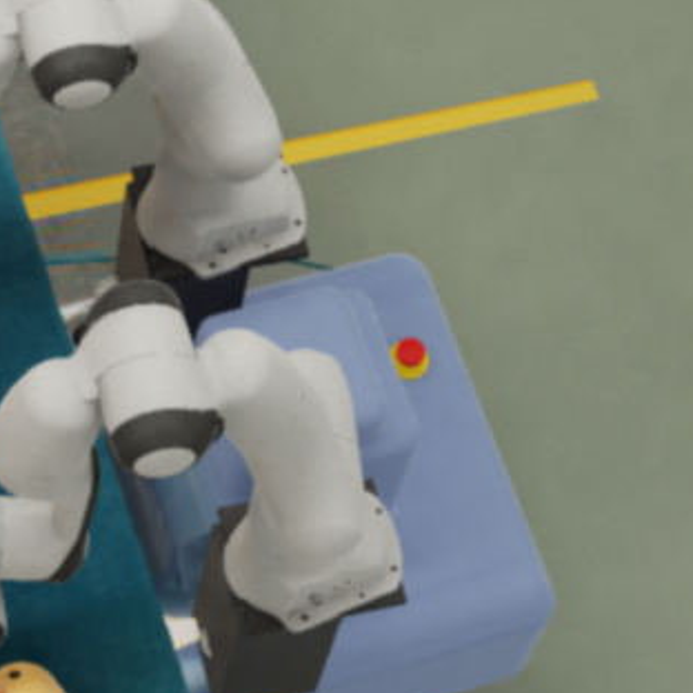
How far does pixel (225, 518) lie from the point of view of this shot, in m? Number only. 3.74
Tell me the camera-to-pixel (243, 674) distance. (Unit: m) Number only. 3.87
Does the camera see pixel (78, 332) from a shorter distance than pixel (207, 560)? yes
